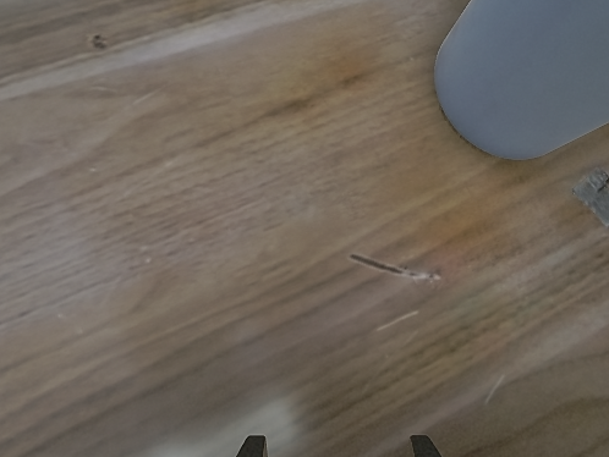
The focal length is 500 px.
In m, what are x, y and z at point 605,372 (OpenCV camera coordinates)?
(0.126, 0.060, 0.204)

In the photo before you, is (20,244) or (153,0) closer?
(20,244)

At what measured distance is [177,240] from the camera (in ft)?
0.61

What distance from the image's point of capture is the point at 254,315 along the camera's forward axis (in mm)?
183

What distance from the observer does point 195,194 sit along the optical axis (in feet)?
0.62

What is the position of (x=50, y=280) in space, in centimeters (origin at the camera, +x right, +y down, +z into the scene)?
(-8.7, 1.8, 17.4)

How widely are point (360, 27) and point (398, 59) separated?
22 millimetres

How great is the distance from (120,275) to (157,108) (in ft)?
0.22

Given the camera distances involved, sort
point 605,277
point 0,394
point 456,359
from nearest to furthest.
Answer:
point 0,394 → point 456,359 → point 605,277

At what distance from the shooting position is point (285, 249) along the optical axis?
19.1 centimetres

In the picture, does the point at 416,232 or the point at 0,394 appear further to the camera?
the point at 416,232

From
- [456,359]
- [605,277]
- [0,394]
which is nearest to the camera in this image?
[0,394]

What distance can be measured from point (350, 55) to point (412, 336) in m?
0.12

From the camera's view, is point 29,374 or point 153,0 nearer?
point 29,374

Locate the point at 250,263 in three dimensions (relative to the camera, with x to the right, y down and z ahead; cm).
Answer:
(-2.0, 1.3, 18.8)

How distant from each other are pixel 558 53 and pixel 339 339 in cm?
12.1

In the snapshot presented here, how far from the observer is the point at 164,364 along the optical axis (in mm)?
174

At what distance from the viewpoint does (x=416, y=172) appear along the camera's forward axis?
0.21 meters

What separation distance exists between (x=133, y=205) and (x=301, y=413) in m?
0.10

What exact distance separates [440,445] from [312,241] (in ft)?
0.30

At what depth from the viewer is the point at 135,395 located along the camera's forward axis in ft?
0.56

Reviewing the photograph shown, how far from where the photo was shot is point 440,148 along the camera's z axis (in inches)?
8.42

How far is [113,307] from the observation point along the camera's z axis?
175 millimetres
